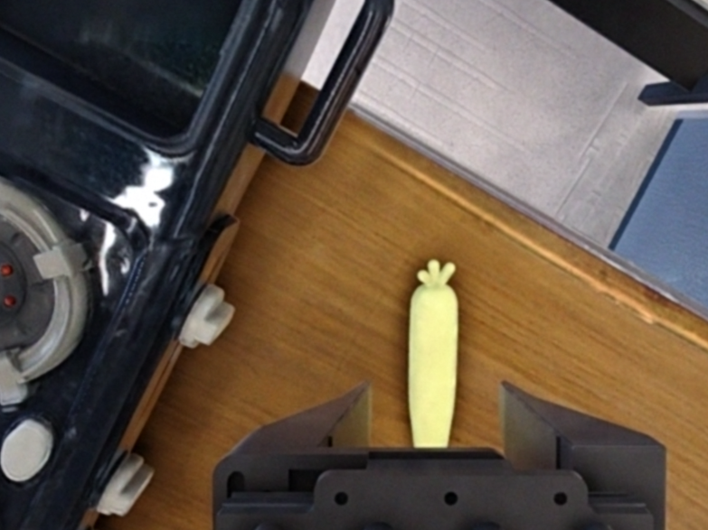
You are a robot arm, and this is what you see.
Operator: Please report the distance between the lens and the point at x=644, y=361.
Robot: 9.9 in
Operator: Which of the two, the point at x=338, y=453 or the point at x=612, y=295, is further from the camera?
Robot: the point at x=612, y=295
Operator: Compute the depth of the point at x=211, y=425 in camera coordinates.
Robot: 11.0 in
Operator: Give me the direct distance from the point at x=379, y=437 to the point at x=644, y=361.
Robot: 5.1 in
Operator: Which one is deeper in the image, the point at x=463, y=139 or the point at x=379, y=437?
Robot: the point at x=463, y=139
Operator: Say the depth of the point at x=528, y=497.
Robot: 3.9 in
